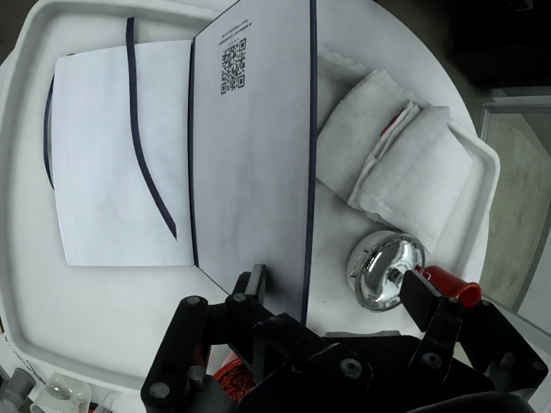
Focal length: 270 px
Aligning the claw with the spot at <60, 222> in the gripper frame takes 251 millimeters to the left and 18 millimeters up.
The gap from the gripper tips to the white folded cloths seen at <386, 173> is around 145 millimeters.
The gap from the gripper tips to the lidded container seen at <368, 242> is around 134 millimeters.
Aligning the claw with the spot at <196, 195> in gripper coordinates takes 107 millimeters to the left and 39 millimeters up.
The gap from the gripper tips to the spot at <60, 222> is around 254 millimeters.
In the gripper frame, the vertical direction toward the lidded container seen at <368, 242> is down.
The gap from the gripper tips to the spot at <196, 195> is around 130 millimeters.
